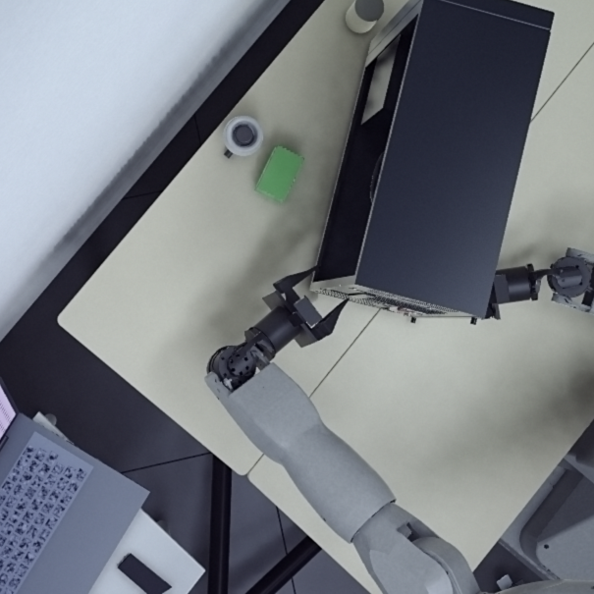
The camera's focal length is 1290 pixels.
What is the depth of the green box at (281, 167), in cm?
217.5
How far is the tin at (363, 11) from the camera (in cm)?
213.5
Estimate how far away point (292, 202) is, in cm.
216.6
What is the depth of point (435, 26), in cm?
178.1
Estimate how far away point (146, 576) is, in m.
2.251
